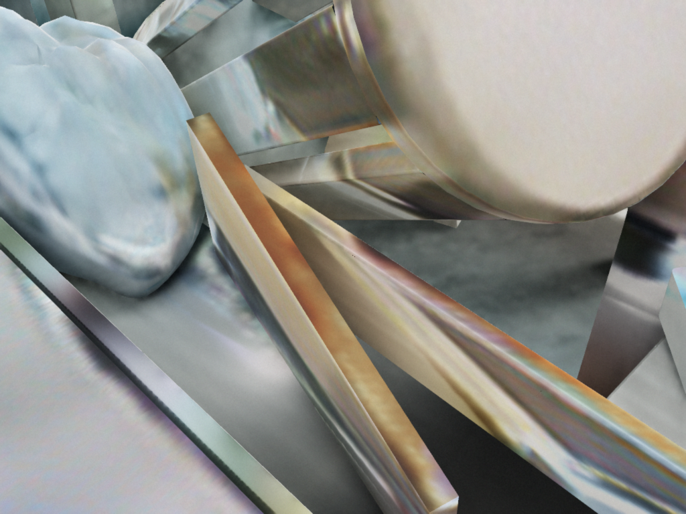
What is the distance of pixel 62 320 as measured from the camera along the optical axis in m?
0.35

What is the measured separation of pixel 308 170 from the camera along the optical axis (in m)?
0.51

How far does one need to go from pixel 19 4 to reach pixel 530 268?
0.89 meters

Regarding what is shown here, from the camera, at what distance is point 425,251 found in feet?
4.76

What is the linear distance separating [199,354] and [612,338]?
364mm

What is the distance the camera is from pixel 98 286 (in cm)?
46.2

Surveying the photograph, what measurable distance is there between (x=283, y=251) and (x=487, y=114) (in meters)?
0.12

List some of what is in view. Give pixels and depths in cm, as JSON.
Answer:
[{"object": "brown wooden board", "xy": [336, 389], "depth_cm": 34.7}]

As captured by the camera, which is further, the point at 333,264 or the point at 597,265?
the point at 597,265

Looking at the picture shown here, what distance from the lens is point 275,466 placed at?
377mm

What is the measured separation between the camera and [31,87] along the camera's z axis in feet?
1.32

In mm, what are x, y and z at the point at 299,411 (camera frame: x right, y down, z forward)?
(-21, 75, 397)

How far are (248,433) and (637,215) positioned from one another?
12.54 inches

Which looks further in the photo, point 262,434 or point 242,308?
point 242,308

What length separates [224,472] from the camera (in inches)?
12.43

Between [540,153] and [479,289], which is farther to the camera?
[479,289]

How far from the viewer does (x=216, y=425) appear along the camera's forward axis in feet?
1.06

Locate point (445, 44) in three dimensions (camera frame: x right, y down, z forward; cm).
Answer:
(4.6, -9.6, 37.0)
